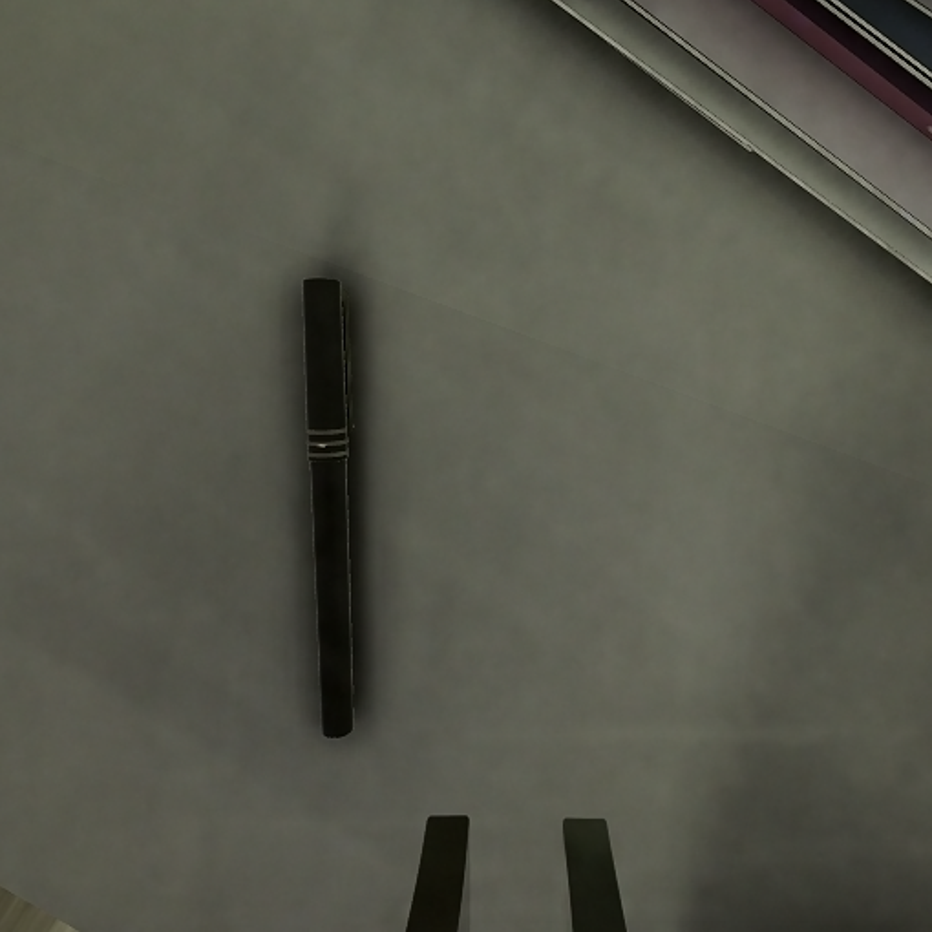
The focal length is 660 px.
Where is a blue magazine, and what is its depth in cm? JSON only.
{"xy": [872, 8], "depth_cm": 15.6}
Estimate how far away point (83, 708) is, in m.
0.202
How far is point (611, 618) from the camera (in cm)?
20.3
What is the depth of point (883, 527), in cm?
20.3
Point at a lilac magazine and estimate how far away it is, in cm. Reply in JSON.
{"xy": [695, 4], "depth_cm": 16.8}
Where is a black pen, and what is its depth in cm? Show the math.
Location: (324, 474)
Edge pixels: (328, 462), (336, 738)
Size in pixels = √((336 − 328)² + (738 − 462)²) = 276 px
Real size ≈ 8.2 cm
Distance = focal length × real size ÷ size in pixels = 660 × 8.2 ÷ 276 = 19.6 cm
